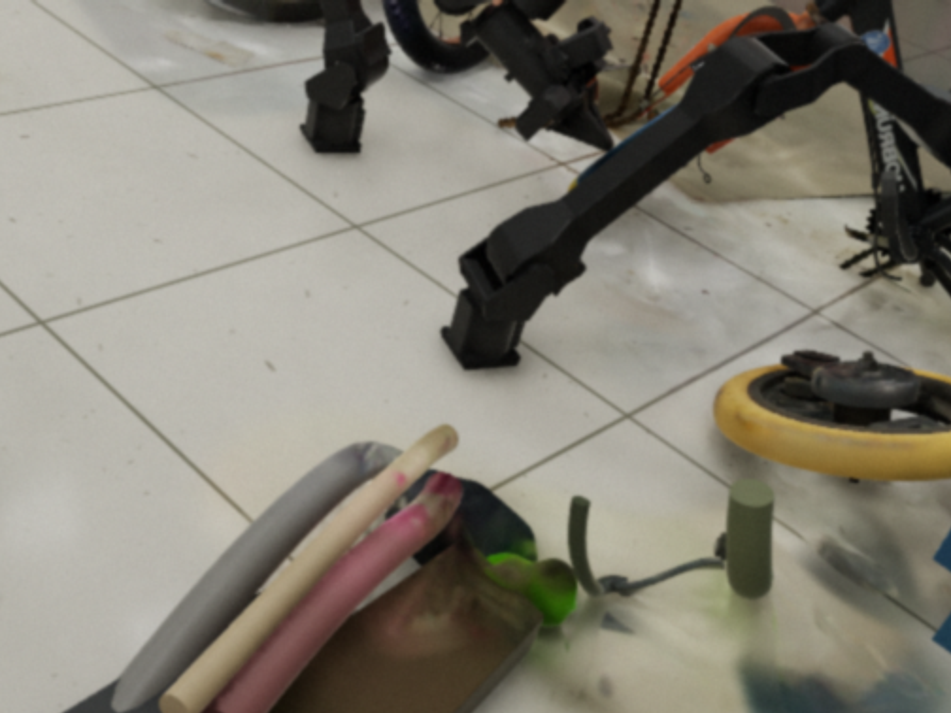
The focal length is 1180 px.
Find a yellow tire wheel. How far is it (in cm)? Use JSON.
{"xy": [929, 449], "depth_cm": 99.6}
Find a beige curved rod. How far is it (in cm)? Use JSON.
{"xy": [182, 708], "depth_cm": 65.9}
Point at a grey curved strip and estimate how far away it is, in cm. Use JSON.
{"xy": [231, 595], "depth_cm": 76.9}
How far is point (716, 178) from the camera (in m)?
1.667
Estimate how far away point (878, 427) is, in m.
1.065
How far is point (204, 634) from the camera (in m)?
0.749
